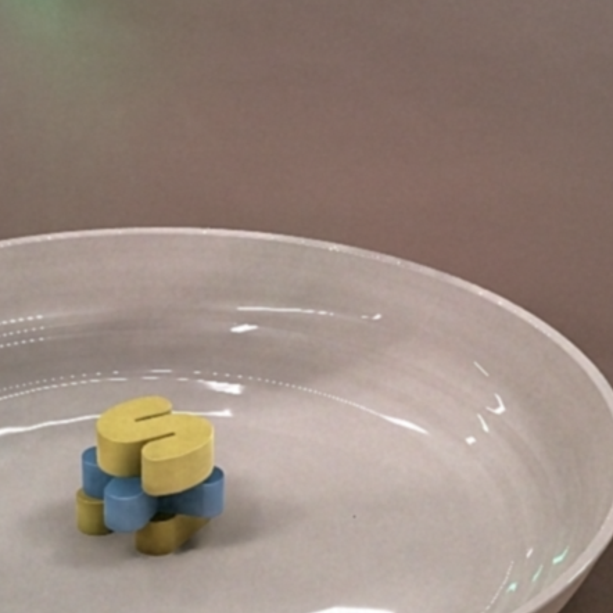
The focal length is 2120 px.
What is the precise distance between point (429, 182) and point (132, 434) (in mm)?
229

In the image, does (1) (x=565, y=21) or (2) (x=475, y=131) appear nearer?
(2) (x=475, y=131)

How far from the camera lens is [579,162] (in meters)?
0.647

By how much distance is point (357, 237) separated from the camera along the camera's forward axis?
0.593 metres

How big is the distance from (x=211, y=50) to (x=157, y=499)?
1.102 feet

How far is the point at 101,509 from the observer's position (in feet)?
1.418

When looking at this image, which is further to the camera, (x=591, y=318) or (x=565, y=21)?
(x=565, y=21)

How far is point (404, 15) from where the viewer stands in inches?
30.57

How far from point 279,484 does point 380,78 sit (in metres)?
0.285

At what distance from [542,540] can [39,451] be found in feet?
0.371

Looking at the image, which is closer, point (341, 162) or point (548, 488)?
point (548, 488)

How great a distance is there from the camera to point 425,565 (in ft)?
1.411

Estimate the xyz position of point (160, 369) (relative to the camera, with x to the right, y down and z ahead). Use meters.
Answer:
(-0.035, 0.015, 0.507)

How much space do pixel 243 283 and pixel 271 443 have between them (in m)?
0.059

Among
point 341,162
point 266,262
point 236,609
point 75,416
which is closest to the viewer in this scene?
point 236,609

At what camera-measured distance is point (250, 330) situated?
514 mm

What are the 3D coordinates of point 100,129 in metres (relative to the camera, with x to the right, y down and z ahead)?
(-0.065, -0.056, 0.666)

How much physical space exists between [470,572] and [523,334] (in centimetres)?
7.0

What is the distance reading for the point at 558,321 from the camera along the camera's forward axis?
54.7 cm

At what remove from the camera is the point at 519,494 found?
45.1cm

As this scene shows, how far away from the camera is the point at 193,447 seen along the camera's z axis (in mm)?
418

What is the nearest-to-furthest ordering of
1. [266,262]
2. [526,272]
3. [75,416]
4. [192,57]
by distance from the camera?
[75,416], [266,262], [526,272], [192,57]

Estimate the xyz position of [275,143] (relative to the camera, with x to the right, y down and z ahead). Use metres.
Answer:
(-0.010, -0.051, 0.657)
